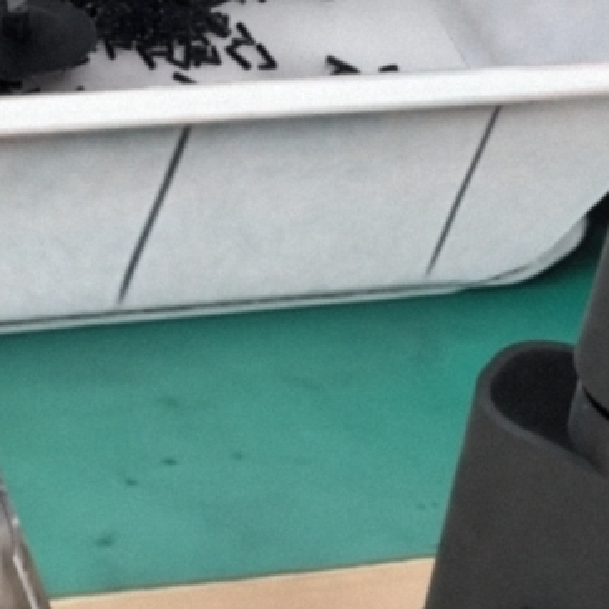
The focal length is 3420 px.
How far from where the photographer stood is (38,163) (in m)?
1.186

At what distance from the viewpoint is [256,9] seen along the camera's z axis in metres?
1.436

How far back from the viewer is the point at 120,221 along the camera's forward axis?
4.013 feet

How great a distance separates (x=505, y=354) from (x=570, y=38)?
522 millimetres

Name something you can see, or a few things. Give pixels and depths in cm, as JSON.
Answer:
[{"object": "black disc", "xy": [55, 47], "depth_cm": 136.9}]

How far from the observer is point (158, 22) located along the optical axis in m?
1.400

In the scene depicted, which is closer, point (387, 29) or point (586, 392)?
point (586, 392)

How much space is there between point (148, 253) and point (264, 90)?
9.0 cm

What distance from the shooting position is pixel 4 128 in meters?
1.153

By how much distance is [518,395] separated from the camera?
2.829 feet

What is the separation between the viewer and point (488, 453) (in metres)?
0.858

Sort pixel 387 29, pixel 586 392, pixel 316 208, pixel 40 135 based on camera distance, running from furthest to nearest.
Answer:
pixel 387 29 > pixel 316 208 > pixel 40 135 > pixel 586 392

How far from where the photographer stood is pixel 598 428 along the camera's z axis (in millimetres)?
839

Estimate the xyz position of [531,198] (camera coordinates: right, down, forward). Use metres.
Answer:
(0.086, -0.040, 1.286)

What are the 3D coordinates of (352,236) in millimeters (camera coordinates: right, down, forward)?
(18, -25, 1271)

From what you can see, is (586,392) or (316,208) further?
(316,208)

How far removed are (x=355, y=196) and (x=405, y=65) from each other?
0.181 meters
